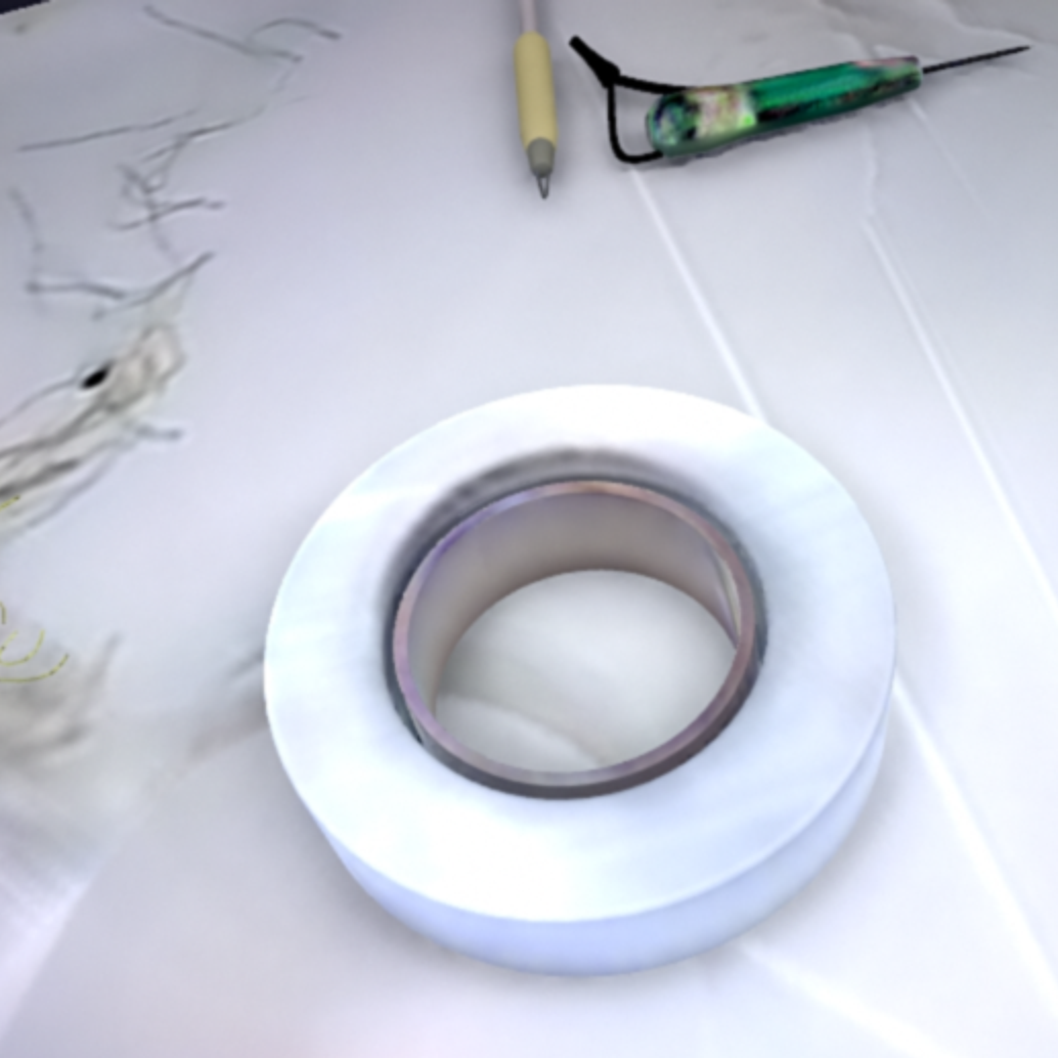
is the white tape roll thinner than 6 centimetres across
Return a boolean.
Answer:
False
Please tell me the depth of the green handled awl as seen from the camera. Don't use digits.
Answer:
Forty-two centimetres
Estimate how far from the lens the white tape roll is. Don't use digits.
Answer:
Twenty-eight centimetres
